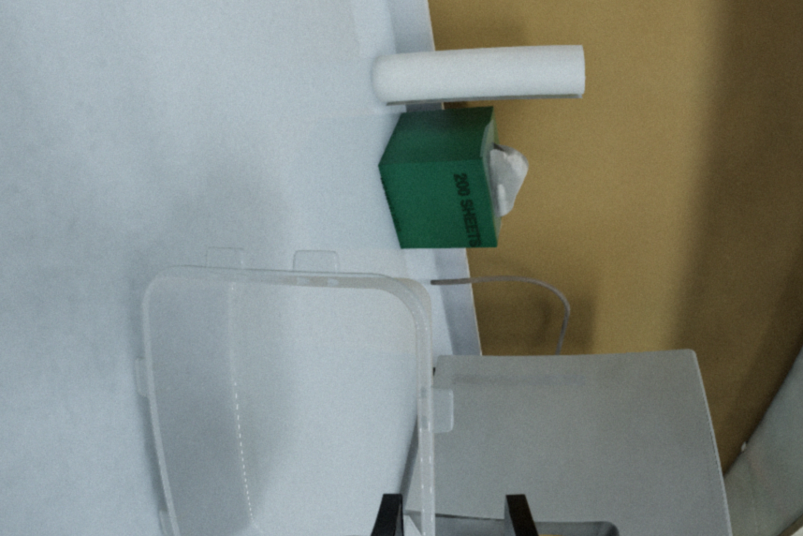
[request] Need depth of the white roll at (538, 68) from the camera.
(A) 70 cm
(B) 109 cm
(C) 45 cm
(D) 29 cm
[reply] C
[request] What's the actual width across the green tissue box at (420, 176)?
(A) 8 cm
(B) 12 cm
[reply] B
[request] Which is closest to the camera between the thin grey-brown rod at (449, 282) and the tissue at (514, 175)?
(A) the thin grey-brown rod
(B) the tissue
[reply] B
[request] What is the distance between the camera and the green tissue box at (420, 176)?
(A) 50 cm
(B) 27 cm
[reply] A
